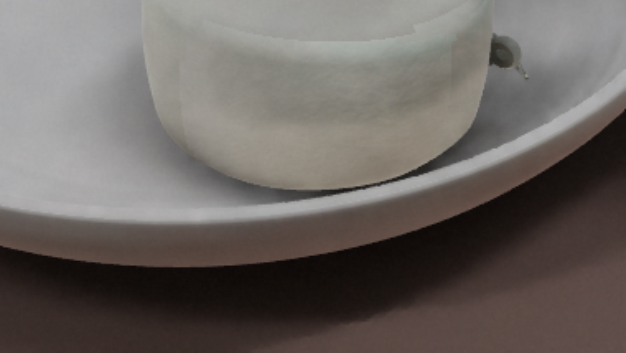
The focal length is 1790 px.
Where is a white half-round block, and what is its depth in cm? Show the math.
Location: (366, 51)
Edge pixels: (141, 26), (484, 87)
Span in pixels = √((484 − 141)² + (87 − 26)²) = 348 px
Actual span ≈ 6.1 cm
Depth = focal length × actual span ÷ span in pixels = 1790 × 6.1 ÷ 348 = 31.4 cm
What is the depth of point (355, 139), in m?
0.30
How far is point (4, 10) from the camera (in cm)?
36.7
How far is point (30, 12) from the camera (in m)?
0.37
